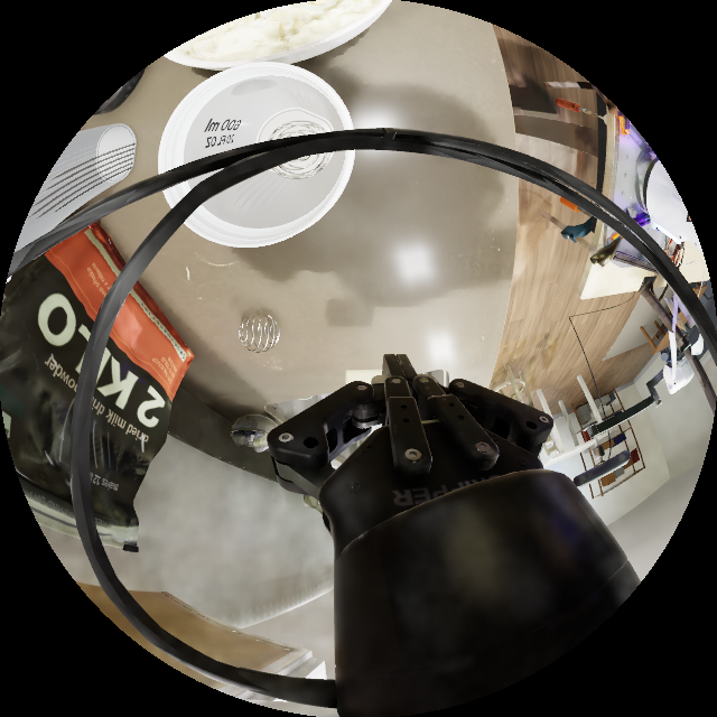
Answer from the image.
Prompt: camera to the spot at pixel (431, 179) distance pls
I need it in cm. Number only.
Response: 18

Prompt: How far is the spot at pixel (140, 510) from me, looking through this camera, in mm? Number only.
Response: 256

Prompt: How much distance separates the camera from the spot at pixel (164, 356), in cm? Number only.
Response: 27

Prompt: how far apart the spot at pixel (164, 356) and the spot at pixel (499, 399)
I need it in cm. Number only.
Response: 37

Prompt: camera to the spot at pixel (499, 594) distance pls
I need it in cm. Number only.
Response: 2

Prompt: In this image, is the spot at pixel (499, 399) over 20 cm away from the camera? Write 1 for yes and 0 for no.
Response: 0

